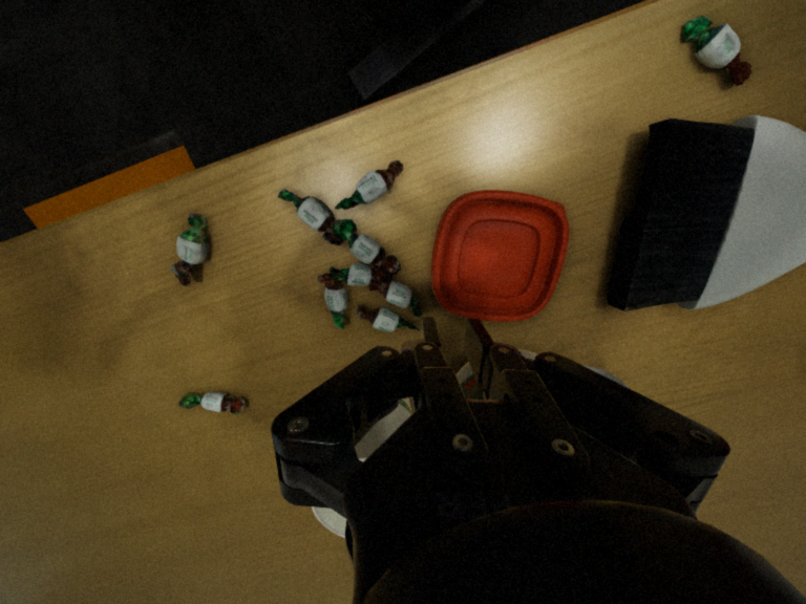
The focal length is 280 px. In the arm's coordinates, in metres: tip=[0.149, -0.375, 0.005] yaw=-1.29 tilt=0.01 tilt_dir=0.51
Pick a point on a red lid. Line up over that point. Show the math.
Red lid: at (502, 232)
Spot straight below the gripper: (434, 291)
Gap right in the picture ≈ 0.054 m
Gap up in the picture ≈ 0.053 m
Picture right, in the arm's axes = (cos(yaw), sin(yaw)) = (cos(-1.29), sin(-1.29)) = (0.277, -0.961)
Picture up, in the arm's axes = (-sin(yaw), cos(yaw)) = (0.961, 0.277)
Move = gap right * picture right + gap up * picture up = 0.054 * (0.277, -0.961) + 0.053 * (0.961, 0.277) = (0.066, -0.037) m
Target = tip + move = (0.149, -0.375) + (0.066, -0.037) = (0.215, -0.412) m
Distance to move = sqrt(0.066^2 + (-0.037)^2) = 0.076 m
Lined up before the move (within 0.02 m)? 0.076 >= 0.02, so no
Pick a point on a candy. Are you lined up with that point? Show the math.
Candy: at (717, 52)
Spot straight below the gripper: (434, 291)
Gap right in the picture ≈ 0.180 m
Gap up in the picture ≈ 0.179 m
Picture right, in the arm's axes = (cos(yaw), sin(yaw)) = (cos(-1.29), sin(-1.29)) = (0.277, -0.961)
Picture up, in the arm's axes = (-sin(yaw), cos(yaw)) = (0.961, 0.277)
Move = gap right * picture right + gap up * picture up = 0.180 * (0.277, -0.961) + 0.179 * (0.961, 0.277) = (0.222, -0.123) m
Target = tip + move = (0.149, -0.375) + (0.222, -0.123) = (0.371, -0.498) m
Distance to move = sqrt(0.222^2 + (-0.123)^2) = 0.254 m
Lined up (within 0.02 m)? 0.254 >= 0.02, so no
